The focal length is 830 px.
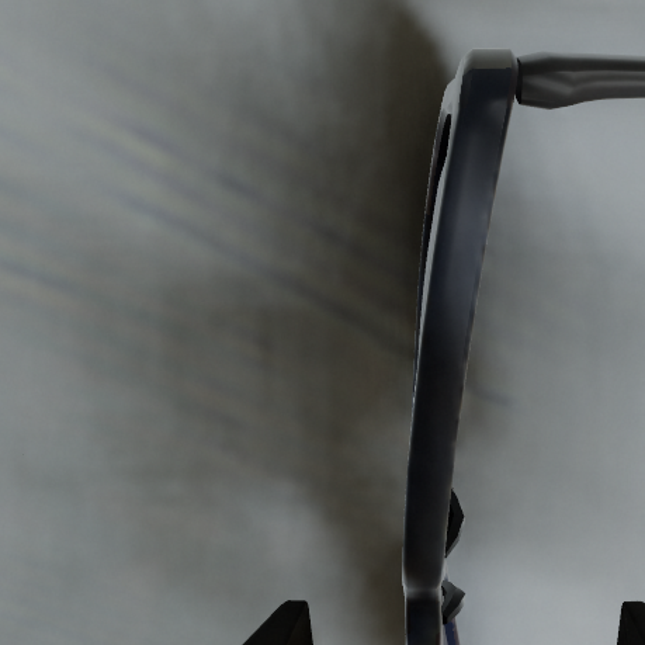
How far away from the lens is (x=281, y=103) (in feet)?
0.423

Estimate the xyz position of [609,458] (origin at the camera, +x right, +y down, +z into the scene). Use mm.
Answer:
(53, 25, 146)

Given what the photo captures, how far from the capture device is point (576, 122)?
12.3cm

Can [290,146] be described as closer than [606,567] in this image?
Yes

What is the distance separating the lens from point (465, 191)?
2.87 inches

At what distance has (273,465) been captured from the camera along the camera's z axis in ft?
0.511

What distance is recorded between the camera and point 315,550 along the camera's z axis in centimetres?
16.3

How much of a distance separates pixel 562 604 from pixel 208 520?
0.242ft

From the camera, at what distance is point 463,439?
14.8 centimetres

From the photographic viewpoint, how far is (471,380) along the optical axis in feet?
0.469

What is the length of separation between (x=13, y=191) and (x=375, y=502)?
0.266 feet

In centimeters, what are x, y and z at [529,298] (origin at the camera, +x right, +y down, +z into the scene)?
(3.5, -0.4, 13.6)

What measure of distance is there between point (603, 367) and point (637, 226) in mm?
25

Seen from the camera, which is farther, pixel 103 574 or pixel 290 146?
pixel 103 574

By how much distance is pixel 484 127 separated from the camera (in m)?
0.071

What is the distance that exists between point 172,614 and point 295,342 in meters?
0.070

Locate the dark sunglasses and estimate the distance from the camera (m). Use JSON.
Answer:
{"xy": [446, 239], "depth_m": 0.074}
